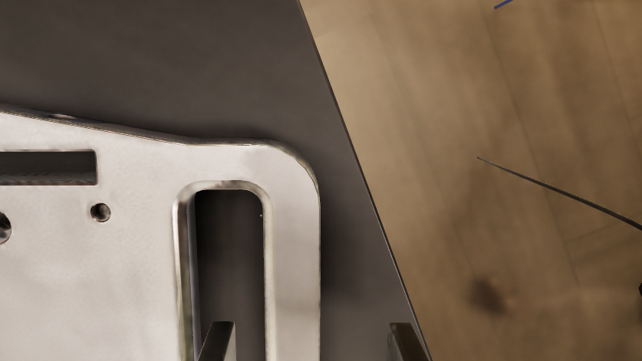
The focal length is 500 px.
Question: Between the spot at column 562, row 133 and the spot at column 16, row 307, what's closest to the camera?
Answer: the spot at column 16, row 307

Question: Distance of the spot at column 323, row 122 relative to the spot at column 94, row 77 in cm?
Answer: 8.4 cm

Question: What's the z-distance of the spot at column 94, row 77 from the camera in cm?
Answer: 17.9 cm

